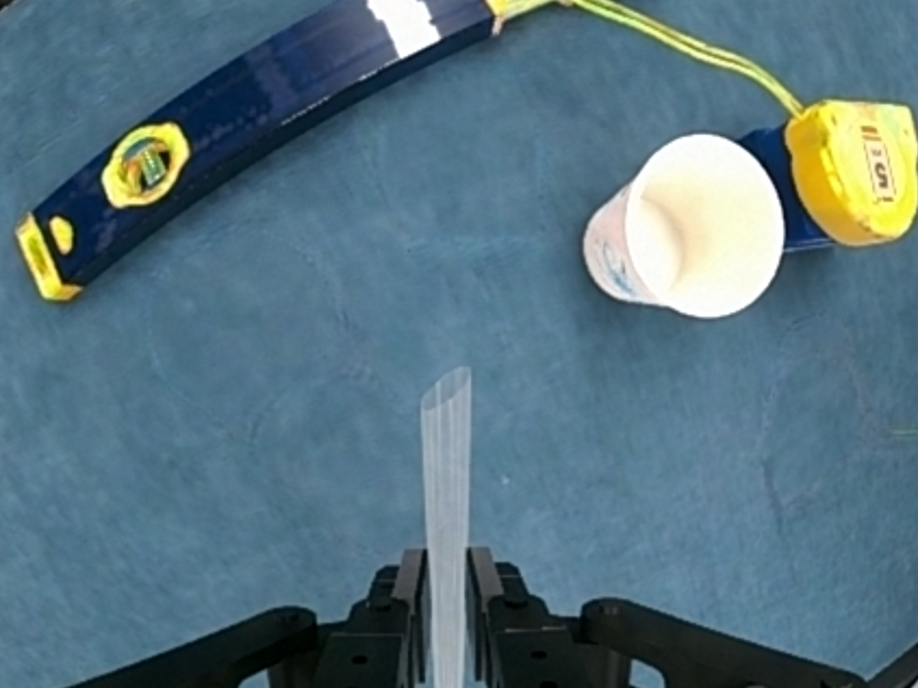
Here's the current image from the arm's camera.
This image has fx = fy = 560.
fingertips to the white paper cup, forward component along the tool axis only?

Along the gripper's pointing direction, the white paper cup lies ahead of the fingertips by 9.1 cm.

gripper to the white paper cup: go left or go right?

To bring the tool in line with the white paper cup, nudge it right.

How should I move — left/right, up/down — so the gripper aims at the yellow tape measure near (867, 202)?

The gripper is lined up with the yellow tape measure once it moves 18.0 cm to the right and 13.2 cm up.

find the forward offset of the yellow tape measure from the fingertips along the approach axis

Ignoring sideways offset, the yellow tape measure is ahead of the fingertips along the tool axis by 4.5 cm.

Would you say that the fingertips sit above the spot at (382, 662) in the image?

Yes.

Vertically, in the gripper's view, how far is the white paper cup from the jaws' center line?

In the gripper's frame, the white paper cup sits relative to its pointing line, up or down, at 10.8 cm up.

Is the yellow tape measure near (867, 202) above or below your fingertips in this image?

The yellow tape measure near (867, 202) appears above the fingertips in the image.

